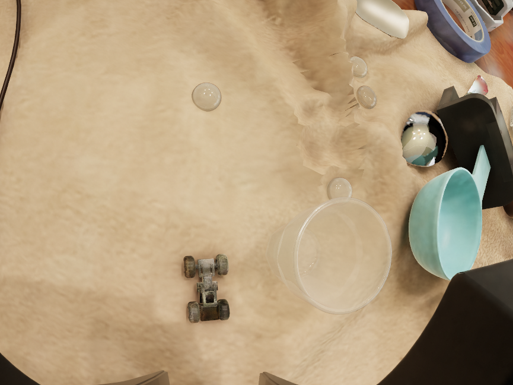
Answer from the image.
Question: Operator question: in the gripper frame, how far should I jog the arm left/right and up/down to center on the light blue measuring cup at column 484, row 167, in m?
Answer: 0.196m right, 0.068m up.

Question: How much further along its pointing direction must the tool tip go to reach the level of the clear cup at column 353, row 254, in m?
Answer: ~0.052m.

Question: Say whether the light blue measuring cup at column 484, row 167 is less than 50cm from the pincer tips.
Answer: Yes.

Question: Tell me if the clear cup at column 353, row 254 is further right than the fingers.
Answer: Yes.

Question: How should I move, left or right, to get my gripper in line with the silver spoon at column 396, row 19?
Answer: Right.

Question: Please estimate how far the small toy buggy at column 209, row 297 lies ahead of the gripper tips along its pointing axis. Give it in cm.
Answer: ~5.5cm.

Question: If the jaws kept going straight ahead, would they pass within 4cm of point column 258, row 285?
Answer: Yes.

